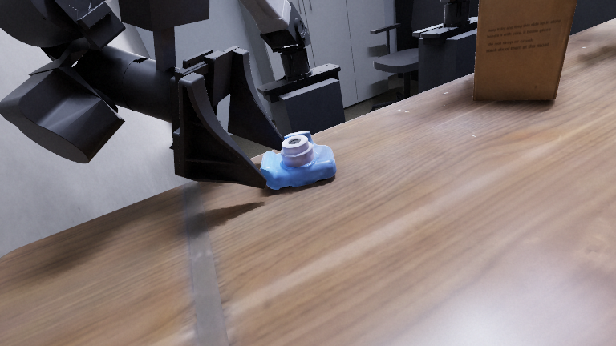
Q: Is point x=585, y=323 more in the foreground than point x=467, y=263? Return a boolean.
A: True
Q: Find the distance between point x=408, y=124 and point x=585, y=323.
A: About 27.0cm
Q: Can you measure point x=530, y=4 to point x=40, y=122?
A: About 48.6cm
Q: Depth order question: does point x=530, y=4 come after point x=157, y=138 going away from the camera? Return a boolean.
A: False
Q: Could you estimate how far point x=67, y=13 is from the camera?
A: About 21.5cm
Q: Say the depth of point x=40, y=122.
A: About 21.9cm
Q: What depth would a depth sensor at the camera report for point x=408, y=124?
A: About 37.0cm
